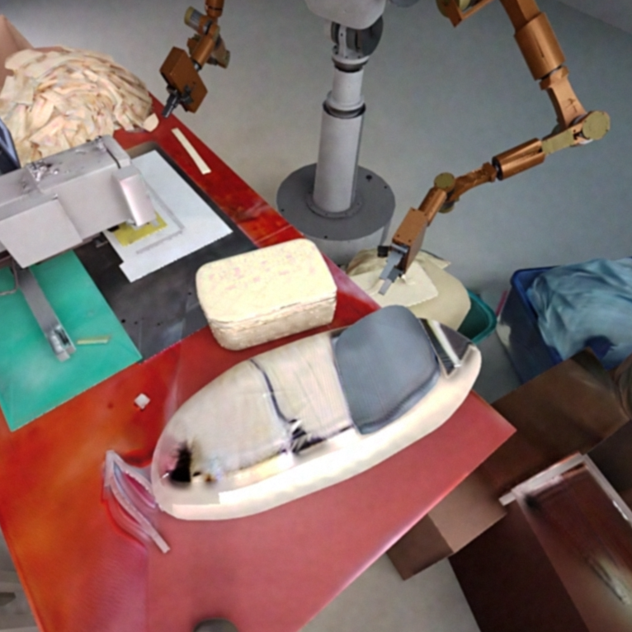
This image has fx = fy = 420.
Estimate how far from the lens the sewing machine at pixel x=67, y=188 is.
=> 0.86 m
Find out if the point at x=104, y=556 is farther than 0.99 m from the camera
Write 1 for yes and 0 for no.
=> 0
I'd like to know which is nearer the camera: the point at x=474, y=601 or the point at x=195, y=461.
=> the point at x=195, y=461
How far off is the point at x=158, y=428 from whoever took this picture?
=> 0.82 m
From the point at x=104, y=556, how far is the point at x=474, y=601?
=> 1.15 m
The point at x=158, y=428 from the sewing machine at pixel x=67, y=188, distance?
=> 0.54 m
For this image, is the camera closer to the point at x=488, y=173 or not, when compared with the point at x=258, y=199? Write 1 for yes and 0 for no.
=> 1
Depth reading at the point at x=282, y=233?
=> 1.16 m
